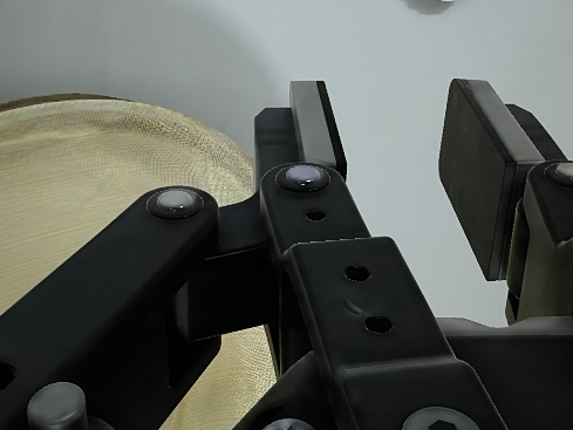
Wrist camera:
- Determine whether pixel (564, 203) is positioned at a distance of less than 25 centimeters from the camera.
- yes
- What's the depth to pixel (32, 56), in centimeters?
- The camera is 28.0 centimeters from pixel (32, 56).
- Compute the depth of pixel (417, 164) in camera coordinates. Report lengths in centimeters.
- 46.2 centimeters, roughly.
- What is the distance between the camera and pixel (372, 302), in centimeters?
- Maybe 8.9 centimeters.
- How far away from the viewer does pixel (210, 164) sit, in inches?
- The depth is 12.3 inches.
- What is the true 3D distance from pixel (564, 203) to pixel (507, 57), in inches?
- Roughly 15.4 inches in a straight line.
